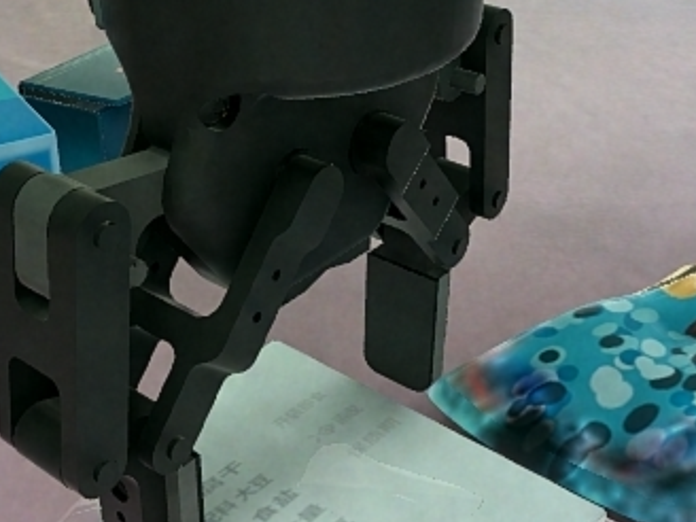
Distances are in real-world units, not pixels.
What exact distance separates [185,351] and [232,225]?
27mm

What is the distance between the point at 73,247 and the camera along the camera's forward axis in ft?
0.575

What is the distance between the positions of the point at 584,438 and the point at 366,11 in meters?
0.157

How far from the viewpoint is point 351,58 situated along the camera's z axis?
185 millimetres

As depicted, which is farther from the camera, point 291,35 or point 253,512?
point 253,512

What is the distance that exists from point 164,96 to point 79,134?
26.4cm

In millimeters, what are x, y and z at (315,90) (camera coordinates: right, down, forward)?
(-6, -29, 187)

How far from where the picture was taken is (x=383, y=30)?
0.185 metres

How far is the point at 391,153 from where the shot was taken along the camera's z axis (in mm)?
228

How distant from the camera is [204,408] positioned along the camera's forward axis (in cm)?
21.9

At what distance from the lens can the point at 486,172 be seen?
0.283 m

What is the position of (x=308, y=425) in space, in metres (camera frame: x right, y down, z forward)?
(-0.010, 0.043, 0.291)

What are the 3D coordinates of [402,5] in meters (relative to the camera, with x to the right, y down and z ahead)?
(0.009, -0.043, 0.184)

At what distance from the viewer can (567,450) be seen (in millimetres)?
297

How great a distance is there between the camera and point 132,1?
18.9 centimetres

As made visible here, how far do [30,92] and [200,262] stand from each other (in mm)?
273

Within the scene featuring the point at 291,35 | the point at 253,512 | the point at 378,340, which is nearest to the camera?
the point at 291,35

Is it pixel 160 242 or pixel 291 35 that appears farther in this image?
pixel 160 242

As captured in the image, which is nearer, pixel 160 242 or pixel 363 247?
pixel 160 242

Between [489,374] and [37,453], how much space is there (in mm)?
152

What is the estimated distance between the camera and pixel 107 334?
18.8cm

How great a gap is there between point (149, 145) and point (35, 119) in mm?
222

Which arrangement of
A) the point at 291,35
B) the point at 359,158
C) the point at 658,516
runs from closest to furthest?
1. the point at 291,35
2. the point at 359,158
3. the point at 658,516
